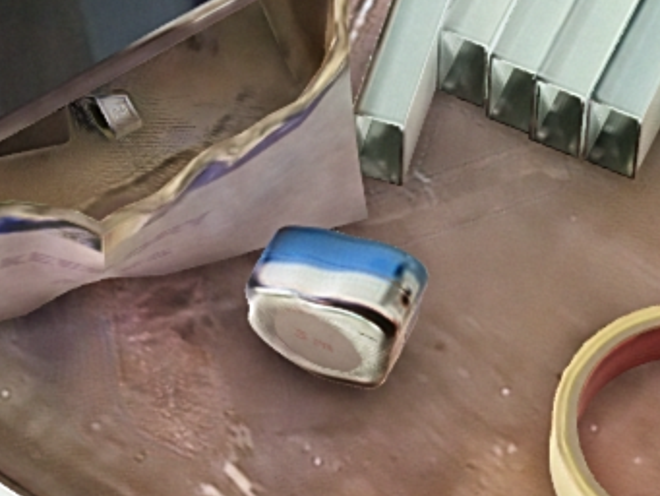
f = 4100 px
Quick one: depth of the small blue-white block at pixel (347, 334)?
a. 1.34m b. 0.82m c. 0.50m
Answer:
a
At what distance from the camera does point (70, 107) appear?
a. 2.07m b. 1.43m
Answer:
b
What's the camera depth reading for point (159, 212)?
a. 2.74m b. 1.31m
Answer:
b
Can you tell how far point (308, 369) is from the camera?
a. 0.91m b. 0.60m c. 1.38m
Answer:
c
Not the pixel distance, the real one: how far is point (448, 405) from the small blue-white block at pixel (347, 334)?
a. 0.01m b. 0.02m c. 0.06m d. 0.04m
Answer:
c
